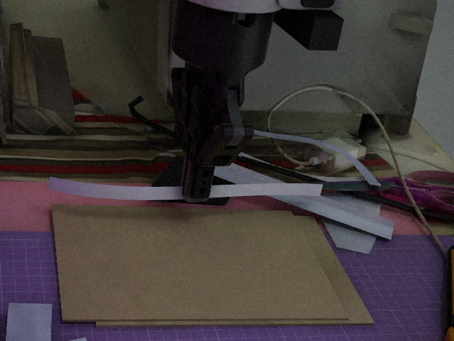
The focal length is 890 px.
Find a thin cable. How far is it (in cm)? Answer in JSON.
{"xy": [423, 221], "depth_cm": 83.0}
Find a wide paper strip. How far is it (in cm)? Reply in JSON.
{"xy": [354, 217], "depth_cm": 81.8}
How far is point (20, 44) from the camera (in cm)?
100.2
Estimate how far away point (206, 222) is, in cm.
77.3
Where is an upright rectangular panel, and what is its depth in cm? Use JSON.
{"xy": [18, 69], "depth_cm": 94.5}
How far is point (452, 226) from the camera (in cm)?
85.7
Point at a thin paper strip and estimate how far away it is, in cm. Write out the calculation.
Location: (115, 191)
Endpoints: (49, 185), (182, 195)
Size in pixels = sqrt((182 - 49)^2 + (195 - 185)^2) = 133 px
True size ≈ 10.9 cm
Distance from the camera = focal length * true size / size in pixels = 890 * 10.9 / 133 = 72.9 cm
